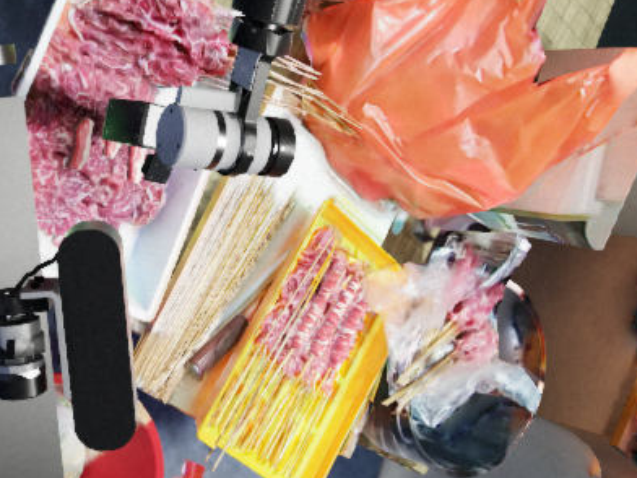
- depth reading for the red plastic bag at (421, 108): 146 centimeters
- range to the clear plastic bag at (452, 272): 157 centimeters
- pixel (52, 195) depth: 132 centimeters
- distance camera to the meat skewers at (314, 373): 152 centimeters
